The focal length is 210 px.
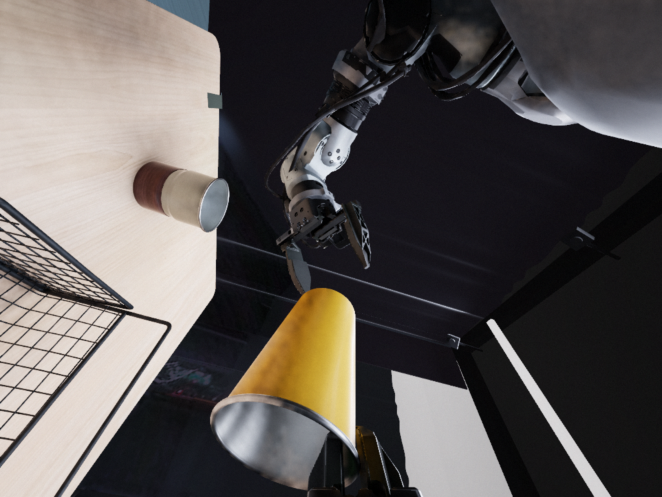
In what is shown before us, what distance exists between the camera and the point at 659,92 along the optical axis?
9.7 centimetres

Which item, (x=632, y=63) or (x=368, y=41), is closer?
(x=632, y=63)

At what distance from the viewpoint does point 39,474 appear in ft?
0.836

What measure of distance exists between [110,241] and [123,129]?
0.418 feet

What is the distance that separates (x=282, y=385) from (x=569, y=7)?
0.228 meters

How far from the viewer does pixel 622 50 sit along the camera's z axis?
0.096 meters

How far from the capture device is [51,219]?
187mm

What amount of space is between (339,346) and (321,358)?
0.020 m

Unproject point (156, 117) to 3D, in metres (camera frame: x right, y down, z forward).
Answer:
(-0.212, -0.160, 0.259)

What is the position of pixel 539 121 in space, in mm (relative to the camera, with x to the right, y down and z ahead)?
(239, -145, 244)

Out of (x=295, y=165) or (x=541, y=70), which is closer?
(x=541, y=70)

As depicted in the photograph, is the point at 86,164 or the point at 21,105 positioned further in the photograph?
the point at 86,164

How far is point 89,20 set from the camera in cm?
17.1

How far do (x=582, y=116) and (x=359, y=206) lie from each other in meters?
0.183

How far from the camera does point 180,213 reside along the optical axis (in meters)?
0.266

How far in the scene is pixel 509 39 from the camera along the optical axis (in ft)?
0.564

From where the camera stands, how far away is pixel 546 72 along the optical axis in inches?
5.42
